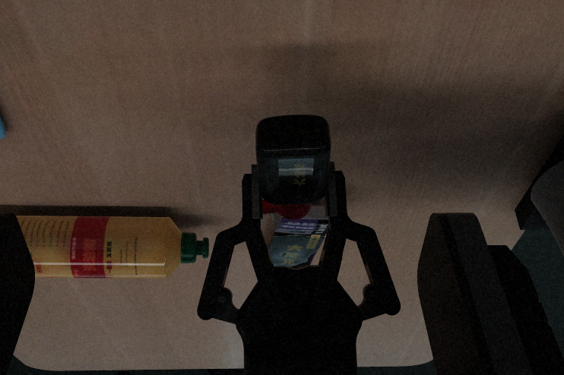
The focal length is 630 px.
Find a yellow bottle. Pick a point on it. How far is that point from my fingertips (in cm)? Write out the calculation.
Where the fingertips would meet: pixel (224, 235), depth ≈ 11.8 cm
Yellow bottle: pixel (115, 236), depth ≈ 60.2 cm
Ahead = object depth - fingertip depth = 60.2 - 11.8 = 48.4 cm
Right of the fingertips ≈ -13.2 cm
Down from the fingertips ≈ 9.8 cm
Distance = √(ahead² + right² + down²) = √(48.4² + (-13.2)² + 9.8²) = 51.1 cm
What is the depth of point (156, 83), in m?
0.47
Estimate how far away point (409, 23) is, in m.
0.42
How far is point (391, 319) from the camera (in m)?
0.91
